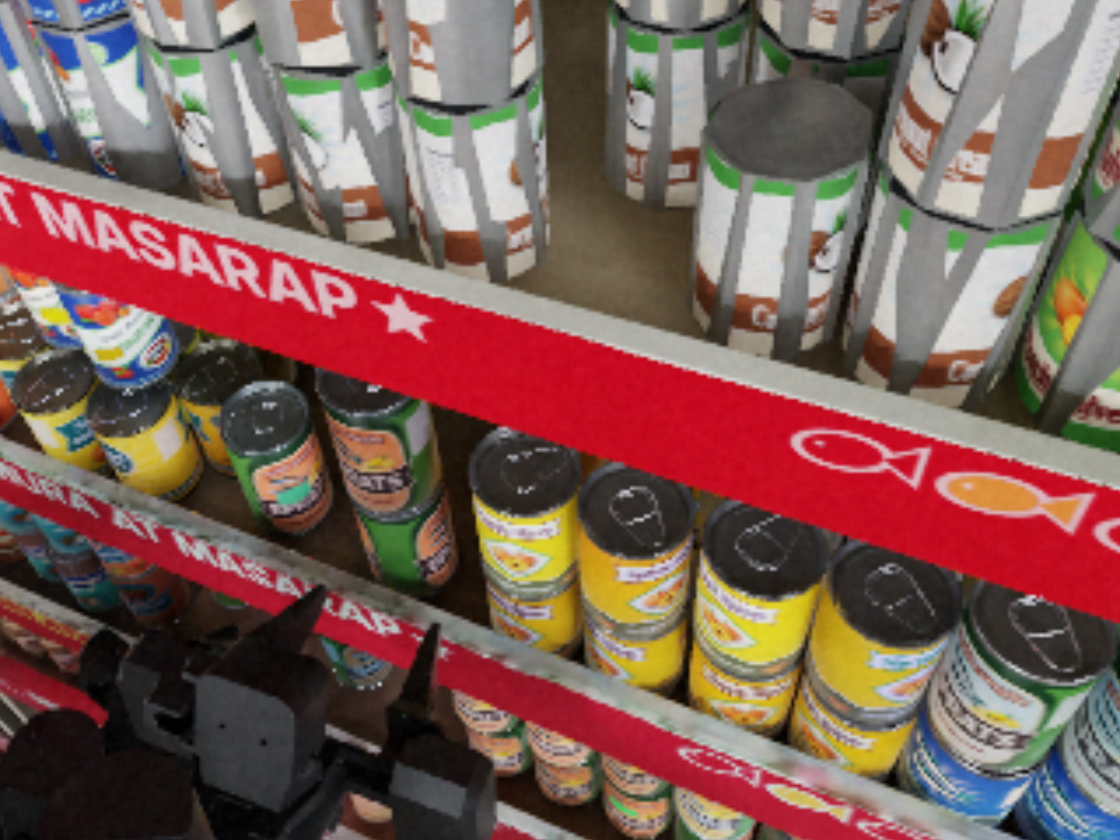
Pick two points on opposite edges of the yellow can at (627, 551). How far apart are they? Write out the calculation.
Actual size ~ 5.0 cm
Edge pixels: (578, 551), (689, 551)
Size in the image = 689 - 578 = 111 px
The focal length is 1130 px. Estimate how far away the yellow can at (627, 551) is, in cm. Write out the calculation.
Depth = focal length * actual size / size in the image = 1130 * 5.0 / 111 = 50.9 cm
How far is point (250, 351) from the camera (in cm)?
70.7
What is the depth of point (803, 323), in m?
0.386
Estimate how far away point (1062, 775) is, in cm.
49.3
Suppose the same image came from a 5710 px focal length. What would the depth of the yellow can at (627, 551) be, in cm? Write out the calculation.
Depth = focal length * actual size / size in the image = 5710 * 5.0 / 111 = 257.2 cm
